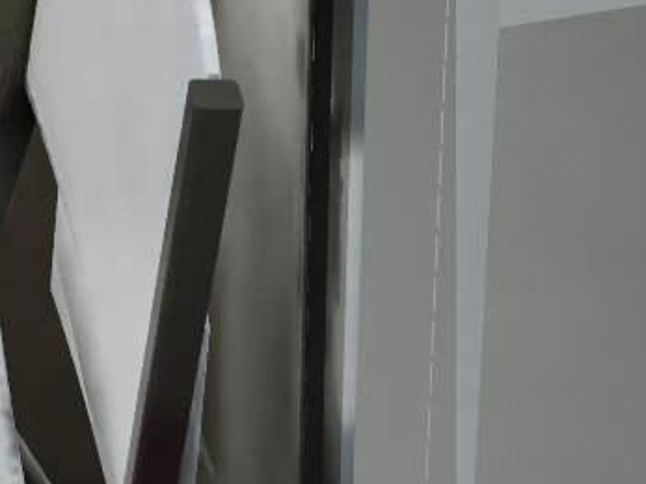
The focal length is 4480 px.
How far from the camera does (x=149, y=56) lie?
208.0 centimetres

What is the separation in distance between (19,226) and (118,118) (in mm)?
606

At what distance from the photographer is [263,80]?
2.635 metres

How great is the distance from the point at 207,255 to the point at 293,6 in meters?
0.586

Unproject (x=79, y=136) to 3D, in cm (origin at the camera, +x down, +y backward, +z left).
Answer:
(-5.3, -226.4, 12.3)

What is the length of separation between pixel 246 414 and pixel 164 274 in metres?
0.893

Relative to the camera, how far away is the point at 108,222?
2184 mm

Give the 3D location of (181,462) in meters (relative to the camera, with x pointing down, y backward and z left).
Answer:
(0.100, -2.030, 0.064)

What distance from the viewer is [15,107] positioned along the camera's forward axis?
7.877ft

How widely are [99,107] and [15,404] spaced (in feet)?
2.216

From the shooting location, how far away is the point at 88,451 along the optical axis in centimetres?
290.5

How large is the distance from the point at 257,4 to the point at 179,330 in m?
0.662

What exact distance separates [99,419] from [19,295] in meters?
0.447

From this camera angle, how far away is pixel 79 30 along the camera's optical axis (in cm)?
226.1

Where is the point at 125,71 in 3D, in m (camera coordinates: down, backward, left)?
(-0.082, -2.145, 0.095)

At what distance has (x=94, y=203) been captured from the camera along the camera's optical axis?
87.62 inches

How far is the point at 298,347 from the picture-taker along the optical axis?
2.660 metres

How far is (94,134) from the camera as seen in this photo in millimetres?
2227
